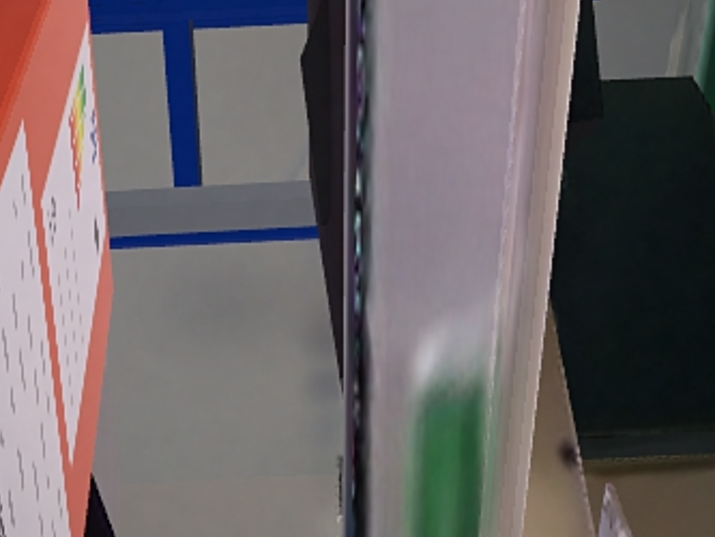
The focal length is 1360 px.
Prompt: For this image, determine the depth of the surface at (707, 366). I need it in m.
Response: 1.184

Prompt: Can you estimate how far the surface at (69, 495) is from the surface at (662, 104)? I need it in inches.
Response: 42.6

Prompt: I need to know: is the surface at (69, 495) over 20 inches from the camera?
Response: Nope

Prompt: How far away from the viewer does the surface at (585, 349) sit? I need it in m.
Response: 1.179

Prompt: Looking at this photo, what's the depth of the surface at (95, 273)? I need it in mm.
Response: 289

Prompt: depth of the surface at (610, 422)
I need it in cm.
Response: 116.5

